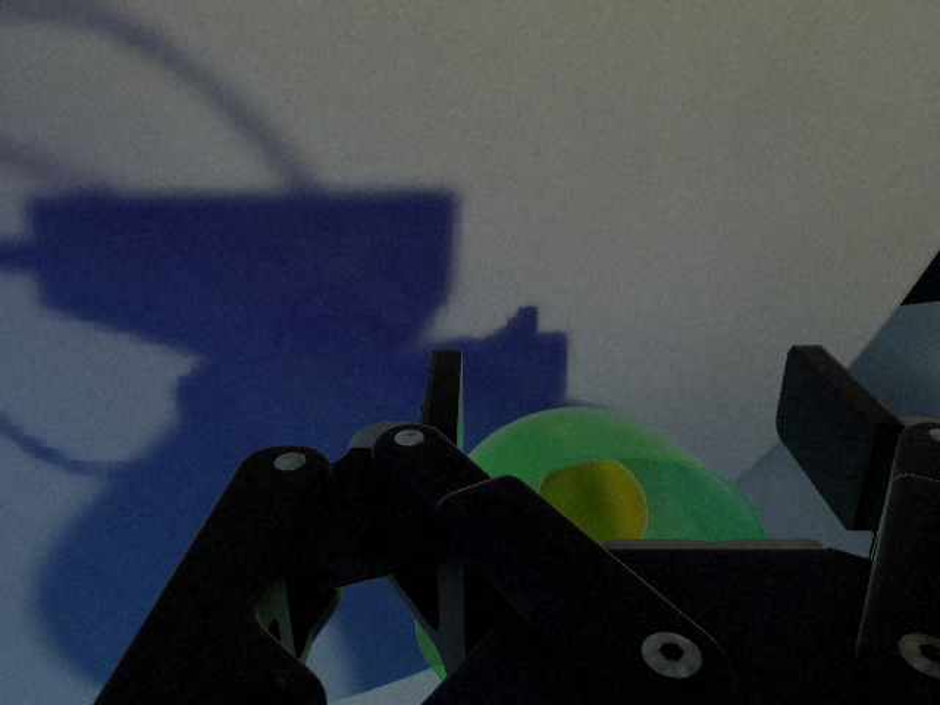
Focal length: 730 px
To be in line with the spot at pixel (x=348, y=680), the fingertips should slide 10.9 centimetres left.
The sideways correction needed to align the end effector with the spot at pixel (x=400, y=223) is 6.6 centimetres left.
In the pointing direction, the distance still to close between the jaws and the spot at pixel (x=400, y=223) is 14.6 centimetres.
